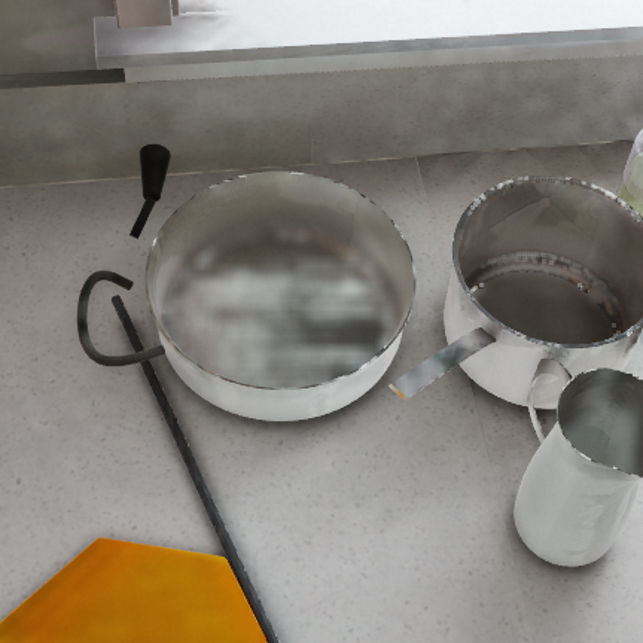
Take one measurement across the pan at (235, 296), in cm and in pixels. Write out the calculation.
Real span ≈ 21.9 cm
Opposite edges: (150, 248), (400, 339)
Span in the image = sqrt((400 - 150)^2 + (339 - 248)^2) = 266 px
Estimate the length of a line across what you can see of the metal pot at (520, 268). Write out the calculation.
Real span ≈ 19.3 cm
Opposite edges: (501, 398), (592, 183)
Span in the image = sqrt((592 - 501)^2 + (398 - 183)^2) = 233 px
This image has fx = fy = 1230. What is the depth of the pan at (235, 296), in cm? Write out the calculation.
Depth = focal length * real span / span in the image = 1230 * 21.9 / 266 = 101.3 cm
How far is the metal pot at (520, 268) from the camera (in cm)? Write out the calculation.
Depth = focal length * real span / span in the image = 1230 * 19.3 / 233 = 101.9 cm
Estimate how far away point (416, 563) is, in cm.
93.0
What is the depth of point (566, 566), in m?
0.939
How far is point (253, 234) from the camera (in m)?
1.090
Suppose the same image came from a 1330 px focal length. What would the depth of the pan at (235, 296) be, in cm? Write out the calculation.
Depth = focal length * real span / span in the image = 1330 * 21.9 / 266 = 109.5 cm
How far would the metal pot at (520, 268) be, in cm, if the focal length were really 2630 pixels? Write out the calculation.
Depth = focal length * real span / span in the image = 2630 * 19.3 / 233 = 217.8 cm
